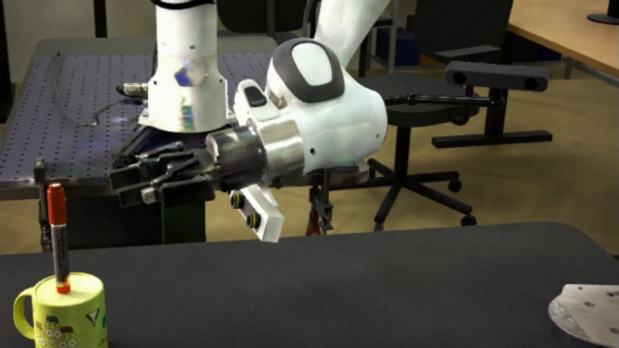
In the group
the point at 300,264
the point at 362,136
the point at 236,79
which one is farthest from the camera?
the point at 236,79

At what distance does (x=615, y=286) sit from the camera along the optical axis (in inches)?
48.42

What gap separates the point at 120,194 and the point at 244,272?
35.6 centimetres

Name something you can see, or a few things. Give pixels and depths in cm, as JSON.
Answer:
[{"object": "marker pen", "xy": [60, 279], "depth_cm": 99.9}]

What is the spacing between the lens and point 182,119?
1.562m

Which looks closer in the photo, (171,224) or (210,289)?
(210,289)

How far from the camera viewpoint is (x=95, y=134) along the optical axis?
1.669 meters

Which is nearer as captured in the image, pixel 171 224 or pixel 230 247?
pixel 230 247

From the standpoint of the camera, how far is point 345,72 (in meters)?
1.096

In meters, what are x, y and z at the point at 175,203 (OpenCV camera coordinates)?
(-0.153, 0.034, 0.960)

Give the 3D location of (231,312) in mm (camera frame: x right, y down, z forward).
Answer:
(-107, 191, 1163)

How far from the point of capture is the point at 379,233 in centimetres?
141.6

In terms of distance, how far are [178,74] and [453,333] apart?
71.2 centimetres

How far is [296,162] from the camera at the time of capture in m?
1.026

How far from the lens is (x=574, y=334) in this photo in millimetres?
1103

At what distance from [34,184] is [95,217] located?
15.12 inches

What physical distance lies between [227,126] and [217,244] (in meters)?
0.376

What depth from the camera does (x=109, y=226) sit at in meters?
1.753
